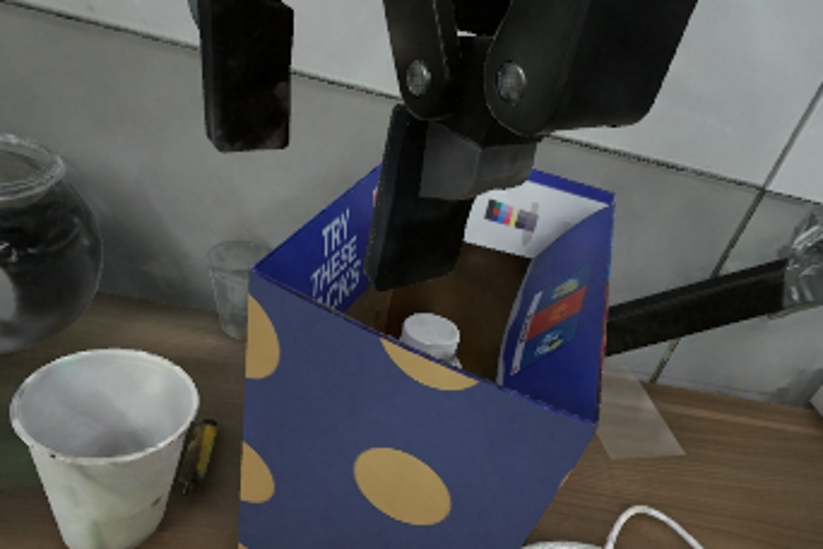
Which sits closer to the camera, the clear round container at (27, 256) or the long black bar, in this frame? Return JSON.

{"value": "clear round container"}

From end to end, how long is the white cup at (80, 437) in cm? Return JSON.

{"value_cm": 12.0}

